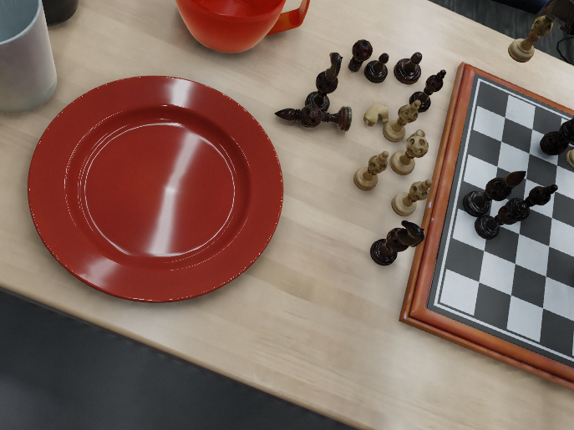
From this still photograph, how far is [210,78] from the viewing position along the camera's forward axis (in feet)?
1.97

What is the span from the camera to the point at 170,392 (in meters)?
1.37

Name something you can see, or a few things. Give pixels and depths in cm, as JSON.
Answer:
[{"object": "red plate", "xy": [211, 196], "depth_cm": 54.0}, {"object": "white cup", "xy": [11, 68], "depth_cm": 45.8}]

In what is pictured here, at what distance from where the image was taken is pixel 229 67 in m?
0.61

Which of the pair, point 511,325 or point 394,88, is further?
point 394,88

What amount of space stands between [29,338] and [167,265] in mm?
1060

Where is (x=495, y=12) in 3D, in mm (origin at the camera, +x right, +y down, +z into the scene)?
(933, -904, 2244)

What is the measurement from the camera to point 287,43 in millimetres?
646

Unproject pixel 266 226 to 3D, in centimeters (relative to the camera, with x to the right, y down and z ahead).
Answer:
(-2.1, 1.2, 52.0)

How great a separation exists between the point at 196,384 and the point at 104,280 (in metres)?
1.02

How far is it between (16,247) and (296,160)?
308 mm

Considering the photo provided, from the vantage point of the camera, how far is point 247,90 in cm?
60.6

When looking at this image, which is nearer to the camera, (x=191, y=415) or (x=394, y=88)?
(x=394, y=88)

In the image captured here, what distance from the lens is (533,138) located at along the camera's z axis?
0.65m

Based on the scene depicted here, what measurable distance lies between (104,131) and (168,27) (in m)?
0.17

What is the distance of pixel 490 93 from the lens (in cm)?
66.6

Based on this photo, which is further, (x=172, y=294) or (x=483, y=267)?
(x=483, y=267)

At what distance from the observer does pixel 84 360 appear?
4.433 feet
